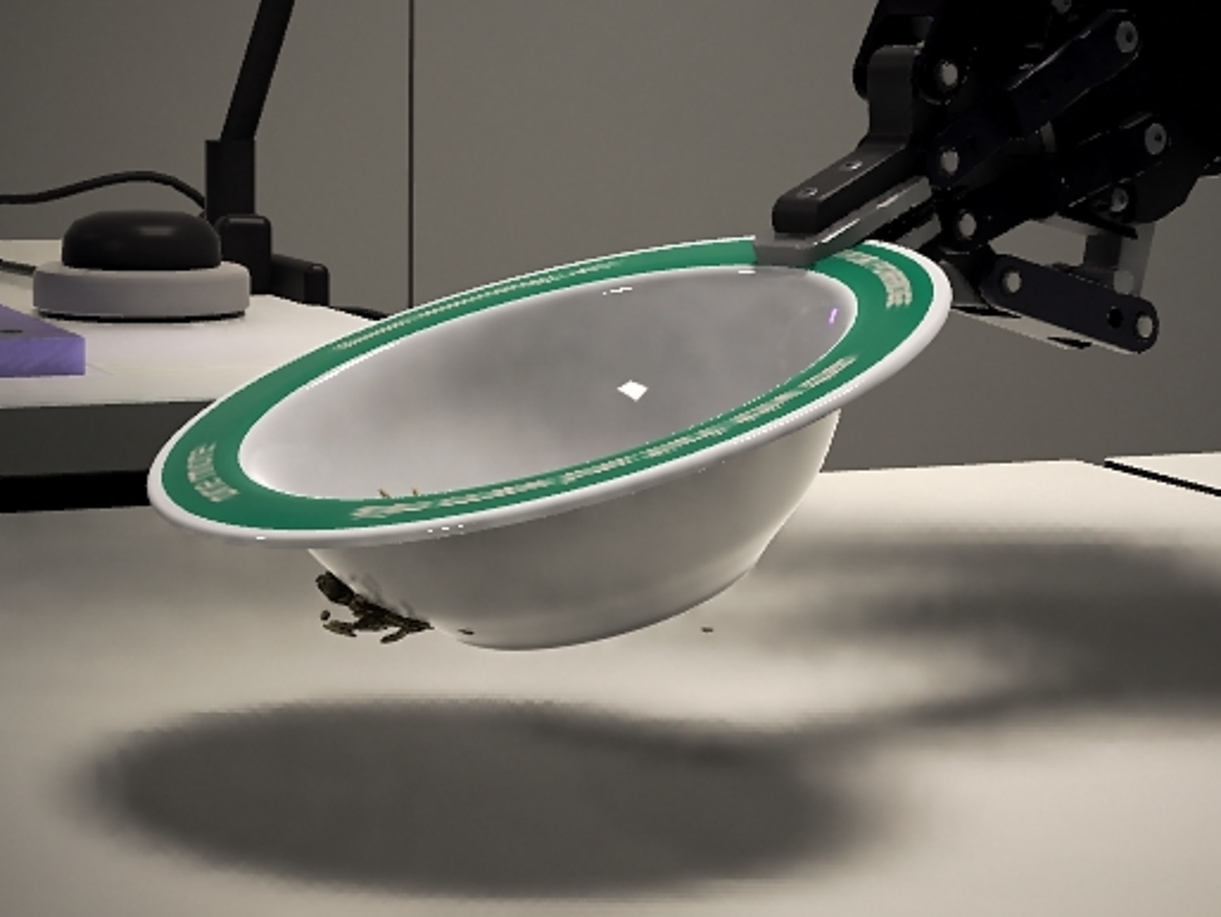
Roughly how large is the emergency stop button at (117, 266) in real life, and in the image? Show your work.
True span ≈ 9.0 cm
Edges: (36, 266), (244, 266)
Apparent span = 244 - 36 = 208 px
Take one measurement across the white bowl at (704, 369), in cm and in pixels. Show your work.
True span ≈ 13.0 cm
Edges: (221, 543), (895, 374)
Apparent span = √((895 - 221)² + (543 - 374)²) = 695 px
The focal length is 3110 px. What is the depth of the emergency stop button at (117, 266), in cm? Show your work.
Depth = focal length · true span / apparent span = 3110 · 9.0 / 208 = 134.6 cm
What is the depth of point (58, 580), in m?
0.834
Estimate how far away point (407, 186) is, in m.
2.616
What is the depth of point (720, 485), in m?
0.591
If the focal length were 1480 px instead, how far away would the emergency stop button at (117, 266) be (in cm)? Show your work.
Depth = focal length · true span / apparent span = 1480 · 9.0 / 208 = 64.0 cm
